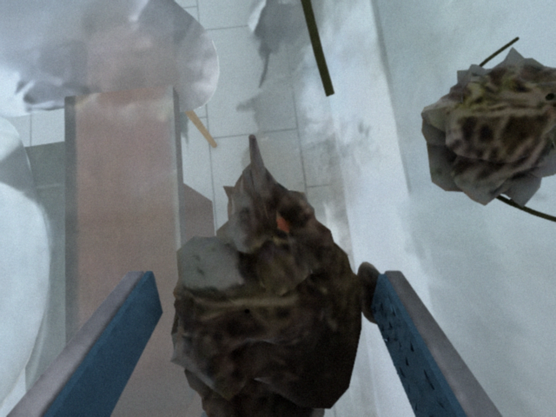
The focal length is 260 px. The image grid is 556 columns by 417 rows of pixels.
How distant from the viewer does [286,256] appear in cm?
8.1

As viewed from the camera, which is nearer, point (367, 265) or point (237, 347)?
point (237, 347)

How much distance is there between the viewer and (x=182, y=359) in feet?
0.293

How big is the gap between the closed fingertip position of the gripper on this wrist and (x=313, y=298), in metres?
0.021

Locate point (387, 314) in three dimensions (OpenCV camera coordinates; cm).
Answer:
(3.6, 3.5, 8.5)

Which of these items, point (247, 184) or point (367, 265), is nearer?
point (247, 184)

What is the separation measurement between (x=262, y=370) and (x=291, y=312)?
0.093 feet

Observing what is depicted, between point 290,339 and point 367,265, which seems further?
point 367,265

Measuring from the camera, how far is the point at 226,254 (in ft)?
0.289

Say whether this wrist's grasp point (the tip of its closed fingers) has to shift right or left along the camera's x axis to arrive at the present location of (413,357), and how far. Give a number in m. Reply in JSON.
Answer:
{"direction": "right", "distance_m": 0.040}

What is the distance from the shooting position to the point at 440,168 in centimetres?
11.6

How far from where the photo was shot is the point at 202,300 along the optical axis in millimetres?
86

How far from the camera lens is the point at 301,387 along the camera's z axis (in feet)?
0.286

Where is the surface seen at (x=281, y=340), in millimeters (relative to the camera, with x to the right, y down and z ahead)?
(1, 41, 80)

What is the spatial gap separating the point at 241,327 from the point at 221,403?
0.121 ft

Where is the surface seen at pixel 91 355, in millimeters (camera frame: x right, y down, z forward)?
(-45, 36, 63)

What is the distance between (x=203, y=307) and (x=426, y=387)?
0.215 feet

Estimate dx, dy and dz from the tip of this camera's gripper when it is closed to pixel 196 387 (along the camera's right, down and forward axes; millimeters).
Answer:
(-26, 38, 3)

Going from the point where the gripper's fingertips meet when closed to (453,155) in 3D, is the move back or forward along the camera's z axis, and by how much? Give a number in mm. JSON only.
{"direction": "forward", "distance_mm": 18}

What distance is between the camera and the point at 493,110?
0.316ft

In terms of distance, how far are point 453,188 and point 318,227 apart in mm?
69

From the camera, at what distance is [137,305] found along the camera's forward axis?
8.2cm

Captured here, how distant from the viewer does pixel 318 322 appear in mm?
80

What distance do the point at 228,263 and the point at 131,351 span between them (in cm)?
3.8
